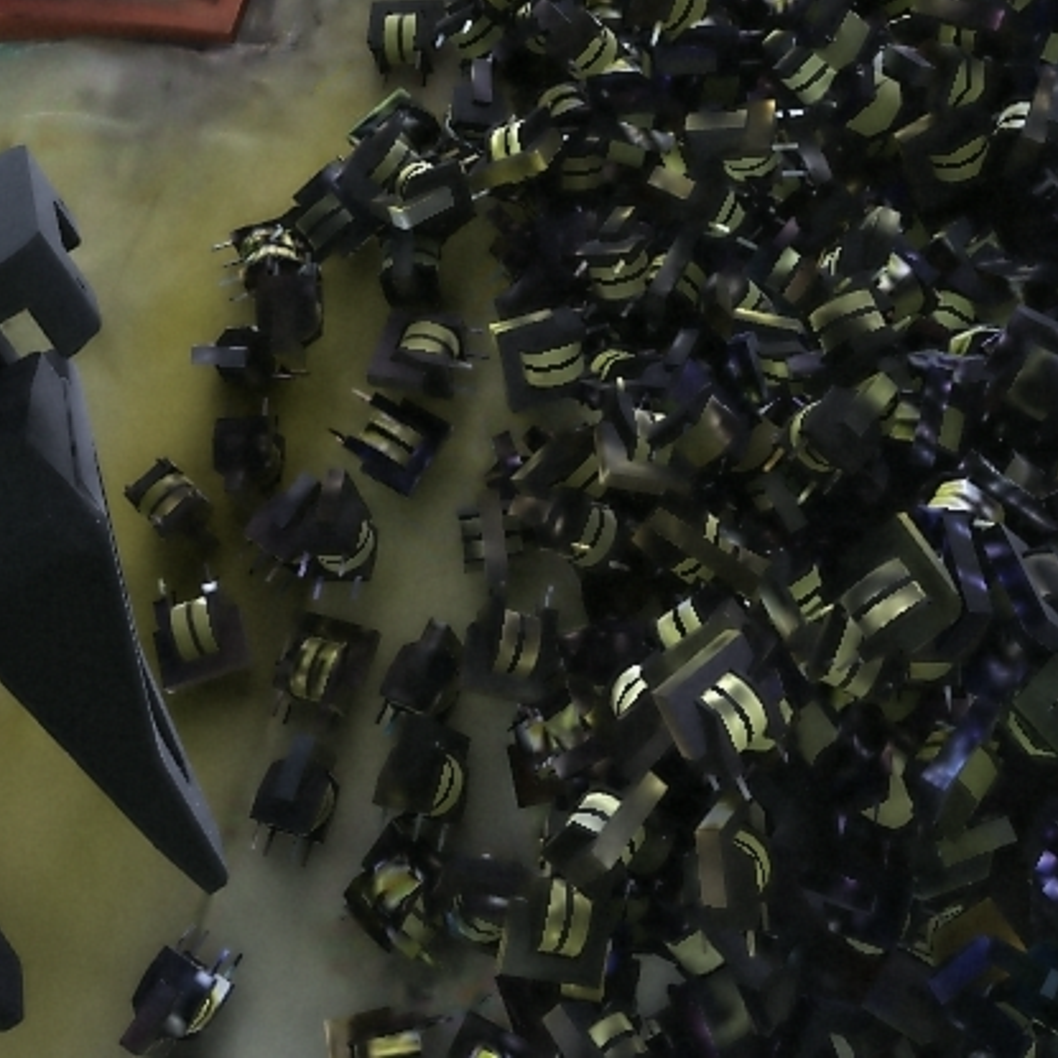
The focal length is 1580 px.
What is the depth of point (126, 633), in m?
0.193
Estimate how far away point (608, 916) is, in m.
0.232
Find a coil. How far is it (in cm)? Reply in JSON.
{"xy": [177, 1000], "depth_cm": 24.0}
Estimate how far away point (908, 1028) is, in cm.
21.5
